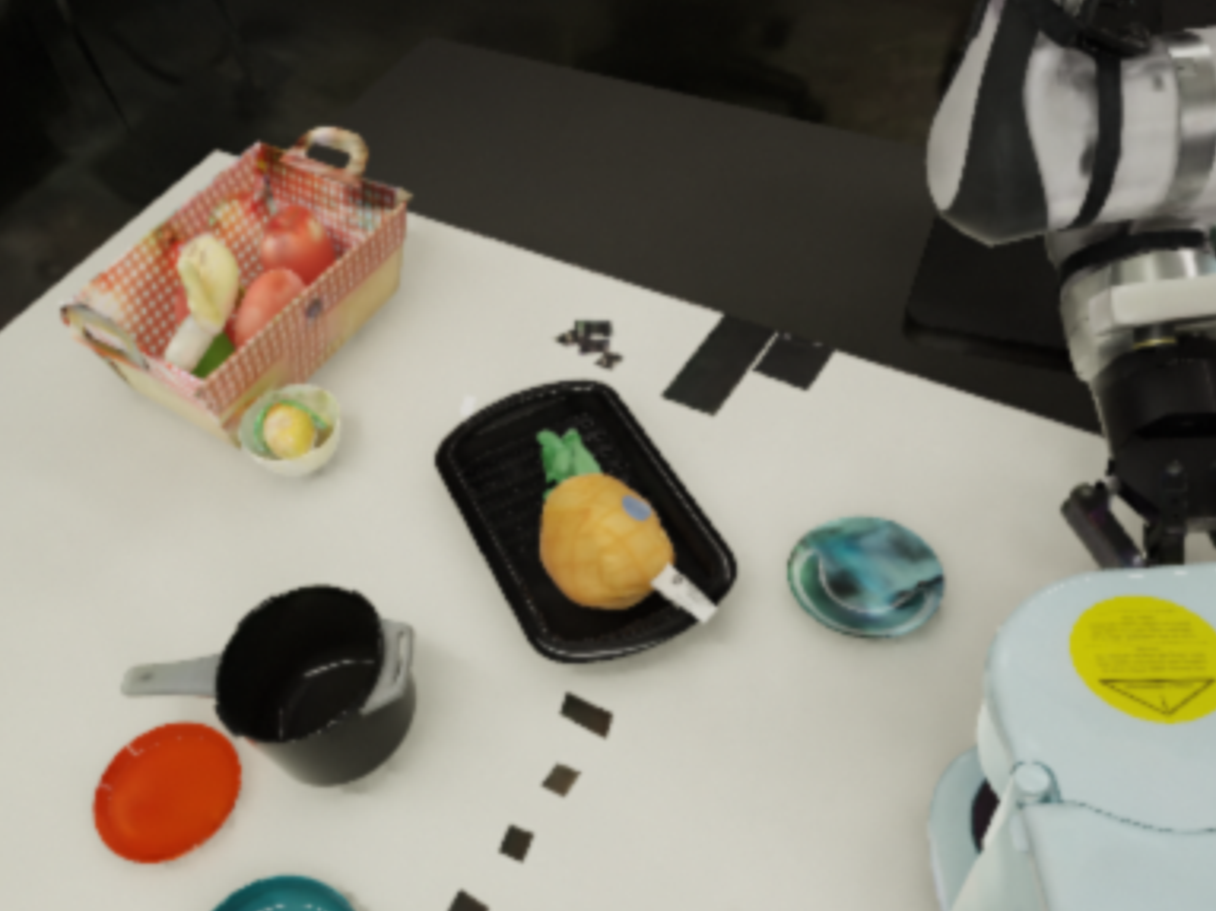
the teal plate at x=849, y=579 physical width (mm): 103
